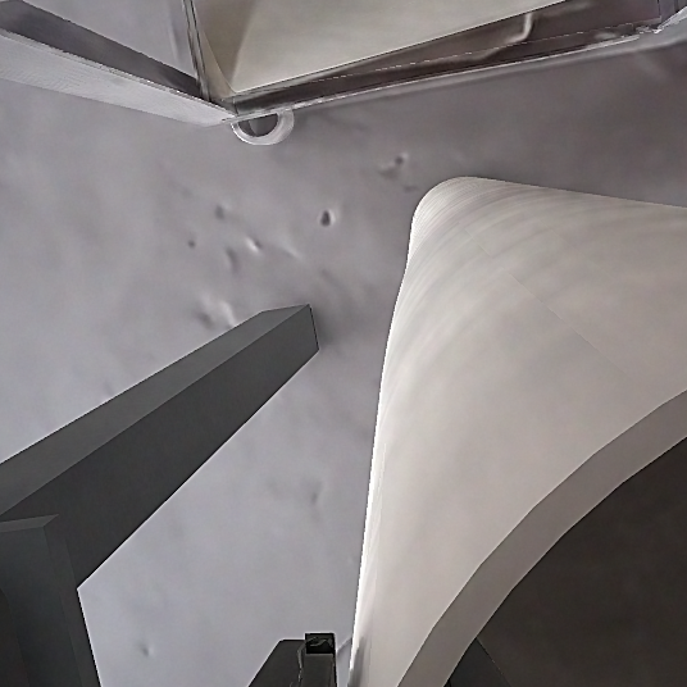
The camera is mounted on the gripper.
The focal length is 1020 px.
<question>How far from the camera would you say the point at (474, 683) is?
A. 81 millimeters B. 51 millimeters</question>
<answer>A.</answer>
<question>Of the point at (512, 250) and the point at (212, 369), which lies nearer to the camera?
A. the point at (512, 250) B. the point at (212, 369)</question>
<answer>A.</answer>
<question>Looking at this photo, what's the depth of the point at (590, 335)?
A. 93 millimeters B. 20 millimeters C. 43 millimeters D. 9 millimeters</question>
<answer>A.</answer>
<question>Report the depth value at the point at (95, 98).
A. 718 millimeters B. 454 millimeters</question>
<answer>A.</answer>
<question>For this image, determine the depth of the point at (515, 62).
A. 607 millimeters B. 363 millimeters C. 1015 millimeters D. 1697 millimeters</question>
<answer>C.</answer>
